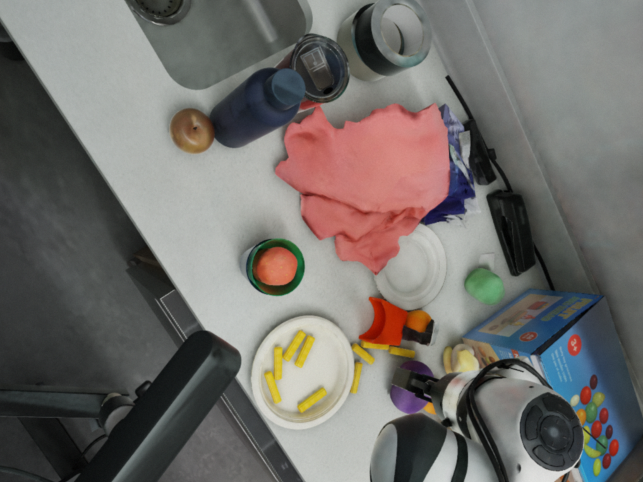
Estimate, in the real 3D scene, the distance from the pink cloth at (351, 186) to the black elongated block at (511, 238). [mm]
Answer: 398 millimetres
For this image, is the pink cloth at (351, 186) less than 2000 millimetres away from the camera?
Answer: yes
Depth estimate for the green plush toy at (478, 278), please. [mm]
Answer: 978 millimetres
